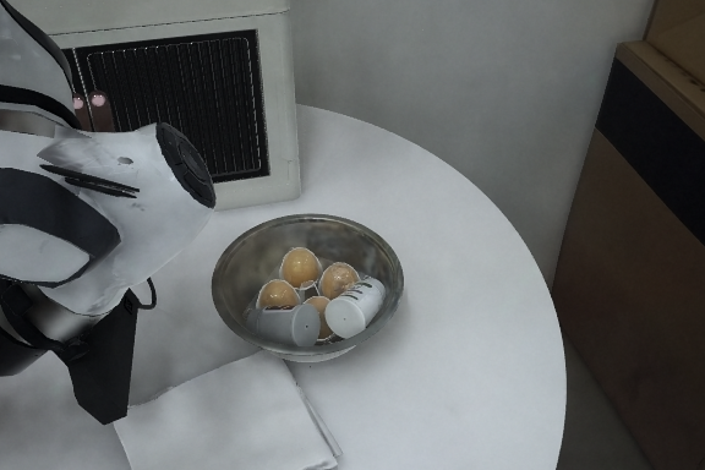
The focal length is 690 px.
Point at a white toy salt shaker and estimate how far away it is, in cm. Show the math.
Location: (345, 312)
Edge pixels: (345, 291), (368, 323)
Apparent span = sqrt((368 - 345)^2 + (323 - 291)^2) = 39 px
Actual span ≈ 3.9 cm
Depth = focal length * actual span / apparent span = 690 * 3.9 / 39 = 69.0 cm
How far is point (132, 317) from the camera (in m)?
0.612
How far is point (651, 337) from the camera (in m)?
1.340
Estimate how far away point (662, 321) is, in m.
1.292
